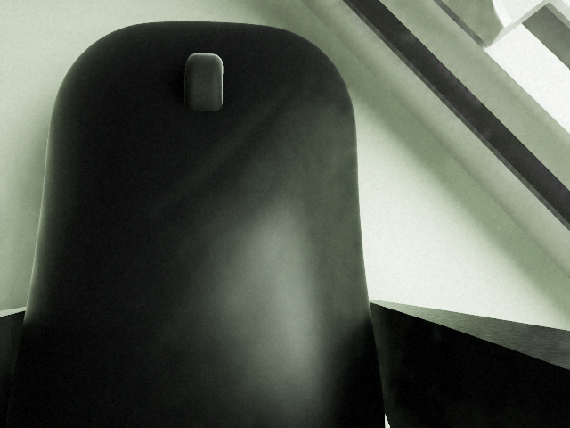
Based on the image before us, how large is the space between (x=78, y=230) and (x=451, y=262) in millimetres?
101

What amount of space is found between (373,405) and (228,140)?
0.169 feet

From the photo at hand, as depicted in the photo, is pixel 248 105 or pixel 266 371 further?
pixel 248 105

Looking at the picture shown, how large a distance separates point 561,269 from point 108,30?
14.7 cm

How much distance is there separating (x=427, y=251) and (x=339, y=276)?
66 mm

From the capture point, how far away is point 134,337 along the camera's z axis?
0.08 m

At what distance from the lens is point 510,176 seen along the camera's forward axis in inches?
5.85

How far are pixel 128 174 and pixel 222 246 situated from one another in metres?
0.02

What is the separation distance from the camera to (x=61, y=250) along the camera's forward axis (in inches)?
3.63

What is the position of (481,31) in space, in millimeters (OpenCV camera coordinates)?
(45, -42, 128)

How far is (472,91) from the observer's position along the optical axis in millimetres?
139

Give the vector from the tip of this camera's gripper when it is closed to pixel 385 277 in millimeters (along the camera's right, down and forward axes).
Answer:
(43, -6, 35)

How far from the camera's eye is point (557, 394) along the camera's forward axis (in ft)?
0.17

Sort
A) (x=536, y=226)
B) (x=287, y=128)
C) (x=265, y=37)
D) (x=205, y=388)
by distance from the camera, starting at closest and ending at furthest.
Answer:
(x=205, y=388) → (x=287, y=128) → (x=265, y=37) → (x=536, y=226)

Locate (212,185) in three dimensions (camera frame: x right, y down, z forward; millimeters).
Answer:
(-12, -5, 93)

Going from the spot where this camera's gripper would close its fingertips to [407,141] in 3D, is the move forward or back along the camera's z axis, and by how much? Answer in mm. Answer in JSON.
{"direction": "forward", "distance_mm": 49}

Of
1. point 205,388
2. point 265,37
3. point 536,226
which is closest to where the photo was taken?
point 205,388

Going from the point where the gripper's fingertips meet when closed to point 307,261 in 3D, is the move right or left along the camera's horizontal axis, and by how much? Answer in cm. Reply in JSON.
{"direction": "right", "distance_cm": 2.0}

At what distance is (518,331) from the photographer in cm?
7.2

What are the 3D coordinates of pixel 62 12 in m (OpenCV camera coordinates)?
(-0.066, -0.059, 0.165)

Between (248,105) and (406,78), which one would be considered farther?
(406,78)

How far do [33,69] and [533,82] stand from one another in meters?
0.13

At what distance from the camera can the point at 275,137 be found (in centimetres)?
10.2

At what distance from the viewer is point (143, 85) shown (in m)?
0.11

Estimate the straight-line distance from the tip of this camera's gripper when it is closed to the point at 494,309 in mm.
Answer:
81

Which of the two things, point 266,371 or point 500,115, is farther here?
point 500,115

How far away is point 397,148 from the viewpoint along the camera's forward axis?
0.536 feet
